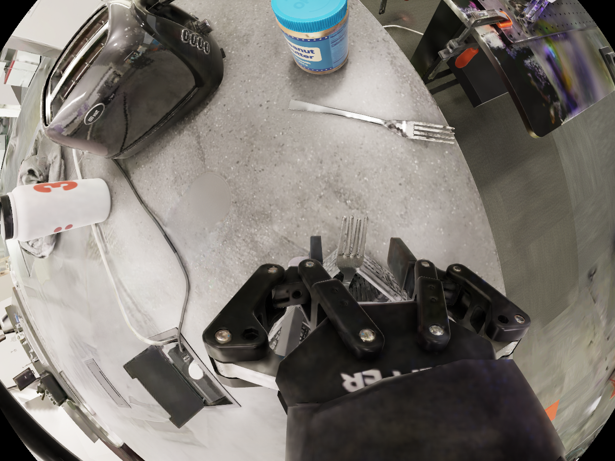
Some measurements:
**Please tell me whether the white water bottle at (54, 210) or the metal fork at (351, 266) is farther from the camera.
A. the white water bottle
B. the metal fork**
A.

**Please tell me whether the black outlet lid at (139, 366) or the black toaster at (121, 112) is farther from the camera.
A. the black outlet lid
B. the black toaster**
A.

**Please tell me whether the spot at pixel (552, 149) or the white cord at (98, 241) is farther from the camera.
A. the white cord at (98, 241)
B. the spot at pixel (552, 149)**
B.

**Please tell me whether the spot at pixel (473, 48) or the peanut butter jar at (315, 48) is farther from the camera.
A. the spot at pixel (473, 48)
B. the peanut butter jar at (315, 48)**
A.

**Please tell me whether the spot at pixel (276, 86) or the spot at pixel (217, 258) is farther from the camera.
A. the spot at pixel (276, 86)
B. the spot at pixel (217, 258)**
B.

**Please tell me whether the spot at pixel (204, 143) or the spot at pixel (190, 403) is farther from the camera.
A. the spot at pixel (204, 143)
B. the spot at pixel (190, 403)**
B.

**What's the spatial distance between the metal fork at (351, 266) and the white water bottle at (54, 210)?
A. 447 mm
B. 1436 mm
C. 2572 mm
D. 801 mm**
A.

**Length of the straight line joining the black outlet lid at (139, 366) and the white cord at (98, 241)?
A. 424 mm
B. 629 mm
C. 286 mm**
C.

